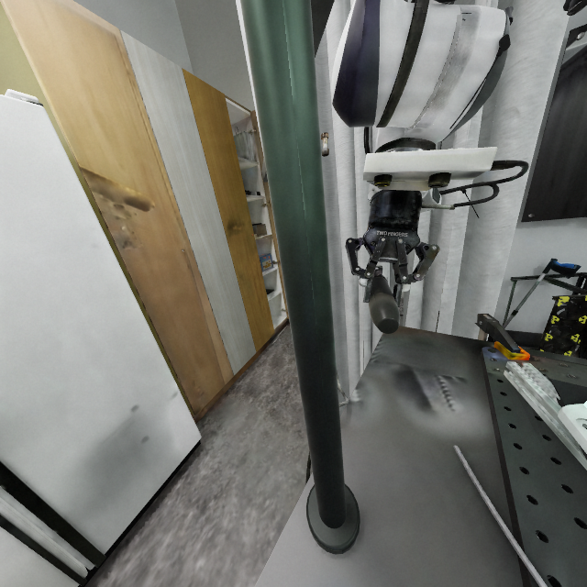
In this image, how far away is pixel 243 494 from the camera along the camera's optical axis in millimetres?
963

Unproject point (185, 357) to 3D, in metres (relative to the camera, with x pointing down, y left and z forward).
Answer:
(0.398, 0.673, 1.200)

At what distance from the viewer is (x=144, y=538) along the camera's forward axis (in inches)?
34.35

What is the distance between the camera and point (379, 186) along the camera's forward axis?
260 millimetres

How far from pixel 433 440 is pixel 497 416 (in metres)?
0.084

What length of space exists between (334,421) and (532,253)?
6.621 ft

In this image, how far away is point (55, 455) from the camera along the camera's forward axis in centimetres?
65.5

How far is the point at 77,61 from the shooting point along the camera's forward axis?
0.756m

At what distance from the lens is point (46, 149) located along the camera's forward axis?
0.610 metres

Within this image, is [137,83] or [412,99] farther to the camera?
[137,83]

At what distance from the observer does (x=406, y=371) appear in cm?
33.9

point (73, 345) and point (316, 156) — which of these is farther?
point (73, 345)

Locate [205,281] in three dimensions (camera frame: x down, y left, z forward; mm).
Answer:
(-84, 595, 1305)

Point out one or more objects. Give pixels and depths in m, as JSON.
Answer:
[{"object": "pantry door", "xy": [86, 108], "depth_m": 0.783}, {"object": "black cylinder", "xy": [382, 303], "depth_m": 0.268}]

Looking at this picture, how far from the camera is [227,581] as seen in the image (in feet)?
2.413

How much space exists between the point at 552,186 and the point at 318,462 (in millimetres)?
1957

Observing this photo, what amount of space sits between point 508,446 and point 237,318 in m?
1.537
